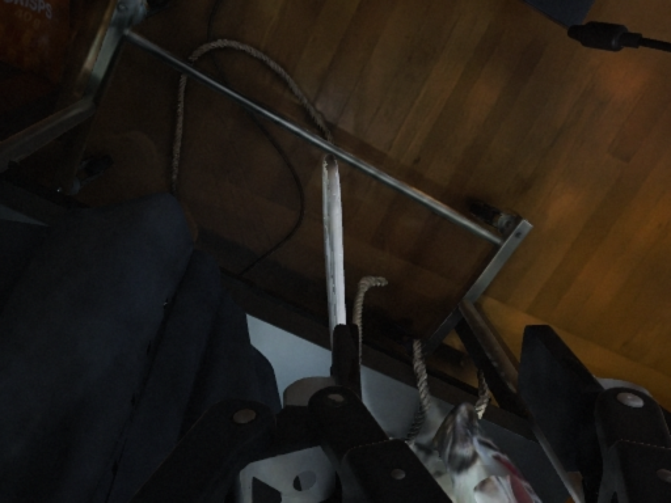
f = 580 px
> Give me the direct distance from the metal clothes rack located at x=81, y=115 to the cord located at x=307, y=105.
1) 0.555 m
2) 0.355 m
2) 0.355 m
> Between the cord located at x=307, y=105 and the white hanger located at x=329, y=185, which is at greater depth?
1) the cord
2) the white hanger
1) the cord
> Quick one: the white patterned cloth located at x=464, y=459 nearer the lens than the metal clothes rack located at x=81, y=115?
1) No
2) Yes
2) Yes
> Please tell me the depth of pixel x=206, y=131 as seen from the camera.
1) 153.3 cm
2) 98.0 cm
2) 98.0 cm
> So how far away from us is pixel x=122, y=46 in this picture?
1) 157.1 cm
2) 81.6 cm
2) 81.6 cm
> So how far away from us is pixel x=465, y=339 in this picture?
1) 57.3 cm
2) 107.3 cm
2) 107.3 cm
